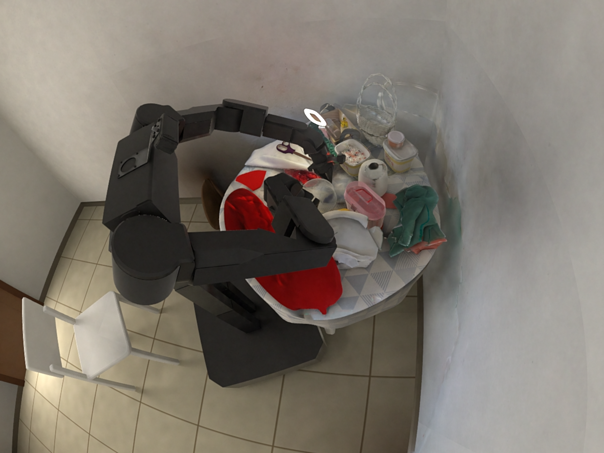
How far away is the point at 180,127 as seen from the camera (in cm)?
67.8

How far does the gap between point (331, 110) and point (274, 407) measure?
60.68 inches

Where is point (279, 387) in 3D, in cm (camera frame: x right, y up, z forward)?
(-12.1, -87.2, 136.2)

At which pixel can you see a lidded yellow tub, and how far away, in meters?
[398, 167], 1.024 meters

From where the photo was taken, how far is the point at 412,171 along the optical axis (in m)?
1.061

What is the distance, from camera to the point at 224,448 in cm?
119.9

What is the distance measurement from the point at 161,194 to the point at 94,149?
1896 mm

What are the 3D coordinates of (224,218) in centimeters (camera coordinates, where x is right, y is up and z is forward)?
(-30.5, 3.1, 109.4)

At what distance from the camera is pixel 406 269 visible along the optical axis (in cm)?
86.1

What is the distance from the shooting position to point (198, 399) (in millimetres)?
1373

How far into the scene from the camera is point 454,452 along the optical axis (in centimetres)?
58.6

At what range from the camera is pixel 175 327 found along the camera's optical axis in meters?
1.642

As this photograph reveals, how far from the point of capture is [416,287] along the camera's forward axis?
4.990 feet

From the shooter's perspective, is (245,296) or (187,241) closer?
(187,241)

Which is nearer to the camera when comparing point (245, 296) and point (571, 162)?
point (571, 162)

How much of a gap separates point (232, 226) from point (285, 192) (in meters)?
0.378

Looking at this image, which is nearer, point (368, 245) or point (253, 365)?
point (368, 245)

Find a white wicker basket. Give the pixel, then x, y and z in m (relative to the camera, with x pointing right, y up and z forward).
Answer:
[376, 120], at (0.328, 0.469, 1.162)

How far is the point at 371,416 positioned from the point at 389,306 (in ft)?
2.336
